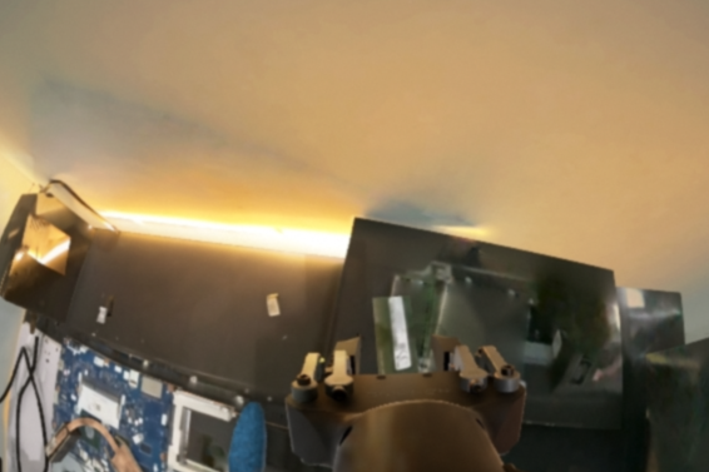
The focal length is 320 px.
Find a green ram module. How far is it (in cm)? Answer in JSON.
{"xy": [397, 362], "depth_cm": 21.7}
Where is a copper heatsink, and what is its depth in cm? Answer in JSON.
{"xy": [59, 446], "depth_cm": 18.5}
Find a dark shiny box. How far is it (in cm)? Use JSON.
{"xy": [44, 247], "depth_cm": 21.0}
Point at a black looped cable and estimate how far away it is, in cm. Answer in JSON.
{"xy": [25, 353], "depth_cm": 23.9}
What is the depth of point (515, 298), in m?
0.232
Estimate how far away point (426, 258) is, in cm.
25.0
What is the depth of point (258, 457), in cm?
20.6
